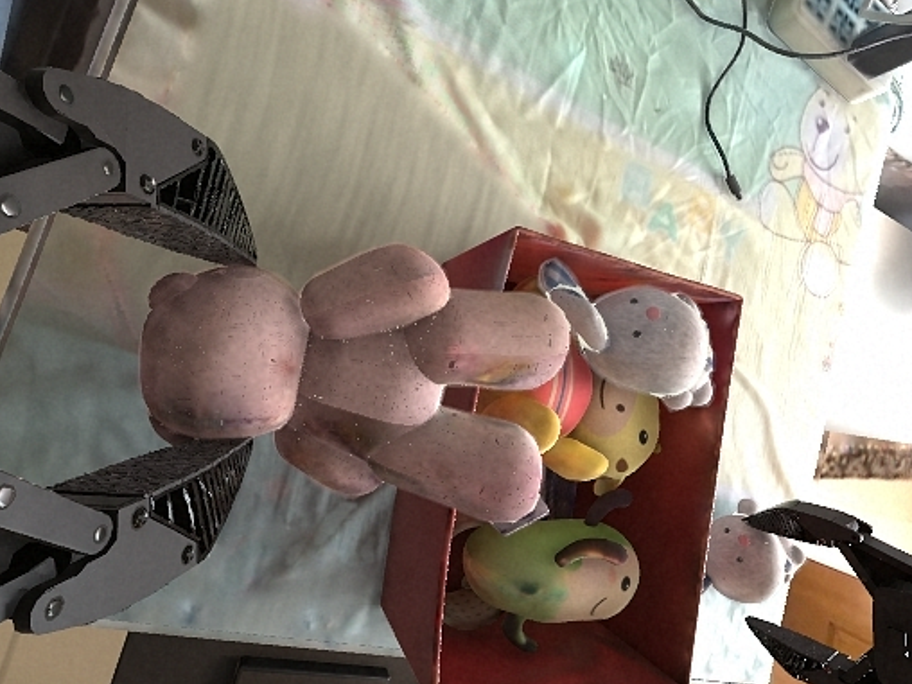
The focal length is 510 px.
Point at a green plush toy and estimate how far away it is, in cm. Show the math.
Position in the image: (596, 577)
Edges: (479, 597), (635, 553)
Apparent span = √((635 - 479)² + (597 - 553)²) = 162 px
Actual span ≈ 12.0 cm
Distance = focal length × actual span / apparent span = 510 × 12.0 / 162 = 37.8 cm
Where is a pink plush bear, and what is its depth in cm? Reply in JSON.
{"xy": [223, 361], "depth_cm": 15.8}
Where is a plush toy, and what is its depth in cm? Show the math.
Position in the image: (614, 336)
Edges: (612, 385), (639, 284)
Apparent span = √((639 - 612)² + (385 - 284)²) = 105 px
Actual span ≈ 7.0 cm
Distance = focal length × actual span / apparent span = 510 × 7.0 / 105 = 34.0 cm
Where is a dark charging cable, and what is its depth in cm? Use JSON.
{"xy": [736, 191], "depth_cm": 52.3}
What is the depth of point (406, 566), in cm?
35.6
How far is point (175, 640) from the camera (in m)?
0.768
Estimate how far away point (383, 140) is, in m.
0.402
